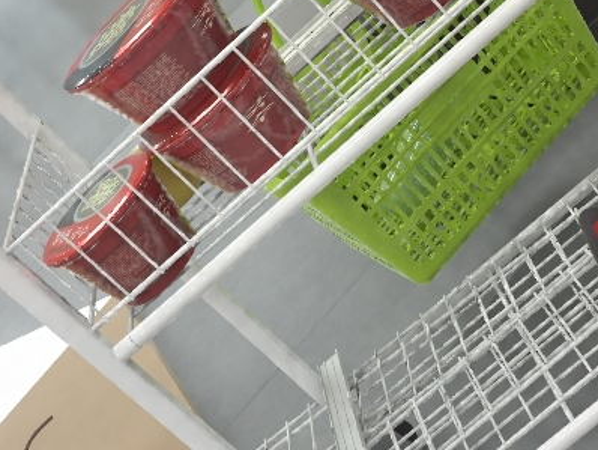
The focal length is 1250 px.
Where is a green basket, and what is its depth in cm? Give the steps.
Pixel: (459, 92)
Edges: (357, 251), (596, 41)
Span in the image = sqrt((596 - 357)**2 + (251 - 41)**2) = 318 px
Real span ~ 30.1 cm
Depth = focal length * real span / span in the image = 1250 * 30.1 / 318 = 118.3 cm
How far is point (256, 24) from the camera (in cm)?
73.6
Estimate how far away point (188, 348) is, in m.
1.734
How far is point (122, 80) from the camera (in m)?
0.781
